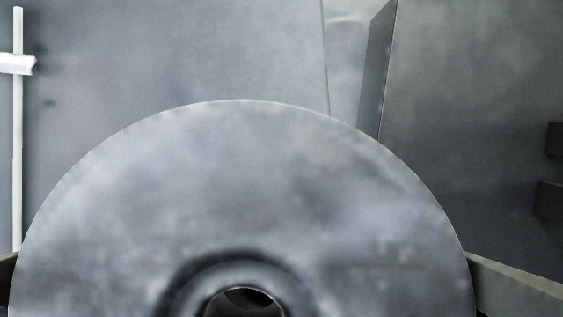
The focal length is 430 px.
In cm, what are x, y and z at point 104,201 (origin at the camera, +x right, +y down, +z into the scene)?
(-3.6, 0.9, 8.6)

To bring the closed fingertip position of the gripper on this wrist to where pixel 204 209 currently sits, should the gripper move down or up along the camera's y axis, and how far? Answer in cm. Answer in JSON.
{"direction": "up", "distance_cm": 1.8}

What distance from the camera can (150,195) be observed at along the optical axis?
86mm

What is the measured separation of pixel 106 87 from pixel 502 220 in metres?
0.619

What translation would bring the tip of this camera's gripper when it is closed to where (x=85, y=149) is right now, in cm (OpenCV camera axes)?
(-16.1, -3.6, 26.5)

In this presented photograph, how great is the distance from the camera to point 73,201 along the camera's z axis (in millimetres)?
86

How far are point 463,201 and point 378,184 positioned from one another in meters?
0.659

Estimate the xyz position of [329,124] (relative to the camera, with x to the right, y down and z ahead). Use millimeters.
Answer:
(9, -7, 85)

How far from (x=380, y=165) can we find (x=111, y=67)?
335 mm

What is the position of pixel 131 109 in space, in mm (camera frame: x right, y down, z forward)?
(-129, -42, 369)

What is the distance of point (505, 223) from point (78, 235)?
2.386ft

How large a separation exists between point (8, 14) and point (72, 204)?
0.359 metres

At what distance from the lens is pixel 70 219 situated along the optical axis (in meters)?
0.086

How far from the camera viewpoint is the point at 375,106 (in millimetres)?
719

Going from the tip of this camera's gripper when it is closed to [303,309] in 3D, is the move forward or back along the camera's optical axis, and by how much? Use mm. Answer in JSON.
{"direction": "back", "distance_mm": 18}

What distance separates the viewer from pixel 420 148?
67.5 cm

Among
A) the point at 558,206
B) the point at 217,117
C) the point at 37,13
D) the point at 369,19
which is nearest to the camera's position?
the point at 217,117

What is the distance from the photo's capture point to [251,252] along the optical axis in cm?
8.7

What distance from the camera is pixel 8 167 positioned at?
0.374 m

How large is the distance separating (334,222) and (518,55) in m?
0.697

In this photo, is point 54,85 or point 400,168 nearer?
point 400,168

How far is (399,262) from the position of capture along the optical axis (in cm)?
8.7

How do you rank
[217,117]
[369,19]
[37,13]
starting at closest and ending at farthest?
[217,117]
[37,13]
[369,19]

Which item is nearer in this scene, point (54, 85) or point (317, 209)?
point (317, 209)

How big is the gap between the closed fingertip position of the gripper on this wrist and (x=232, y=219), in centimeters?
2.7

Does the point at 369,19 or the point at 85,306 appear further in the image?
the point at 369,19

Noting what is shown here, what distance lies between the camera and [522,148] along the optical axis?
67.5 centimetres
